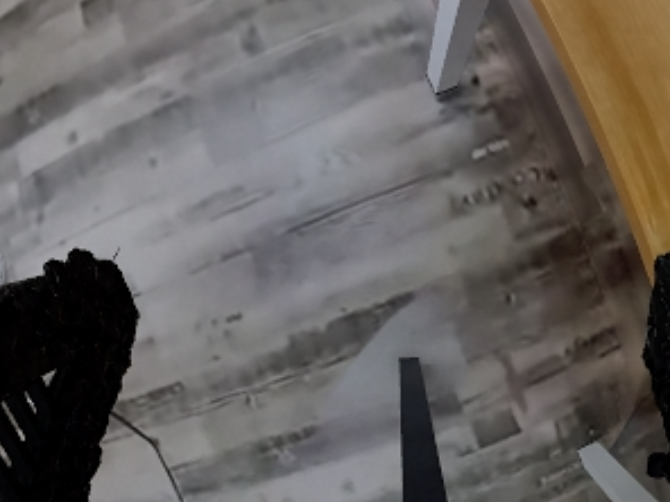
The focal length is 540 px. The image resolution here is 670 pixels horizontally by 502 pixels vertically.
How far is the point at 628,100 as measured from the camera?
34.5 cm

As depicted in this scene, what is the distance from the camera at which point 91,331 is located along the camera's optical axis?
83mm

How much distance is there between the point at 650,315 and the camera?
8.0 centimetres

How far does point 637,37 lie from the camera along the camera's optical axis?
342 mm

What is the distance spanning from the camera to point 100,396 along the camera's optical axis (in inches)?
3.23

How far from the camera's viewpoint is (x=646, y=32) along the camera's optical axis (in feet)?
1.119

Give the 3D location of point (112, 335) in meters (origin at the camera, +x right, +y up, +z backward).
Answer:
(-0.039, -0.015, -0.087)

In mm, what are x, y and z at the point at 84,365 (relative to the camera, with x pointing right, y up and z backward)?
(-40, -18, -78)

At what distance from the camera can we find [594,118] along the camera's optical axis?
0.356m

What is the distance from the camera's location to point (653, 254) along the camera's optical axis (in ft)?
1.132

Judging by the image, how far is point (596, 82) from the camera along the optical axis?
13.68 inches
